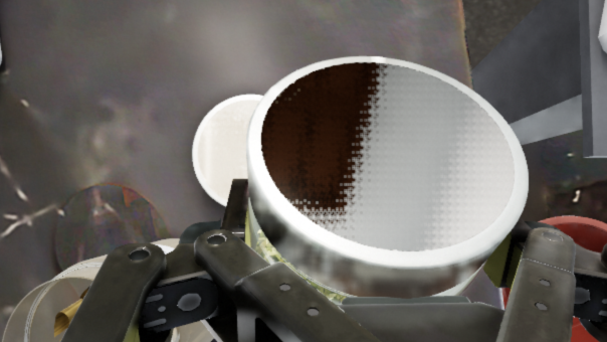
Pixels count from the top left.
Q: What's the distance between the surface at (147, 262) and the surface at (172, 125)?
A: ~22.2 centimeters
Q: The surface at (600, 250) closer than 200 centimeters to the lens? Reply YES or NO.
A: YES
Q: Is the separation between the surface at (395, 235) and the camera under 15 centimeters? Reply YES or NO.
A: YES
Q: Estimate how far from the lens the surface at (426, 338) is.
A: The depth is 8.7 centimeters.
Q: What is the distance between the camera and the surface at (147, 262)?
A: Around 10.3 centimeters.
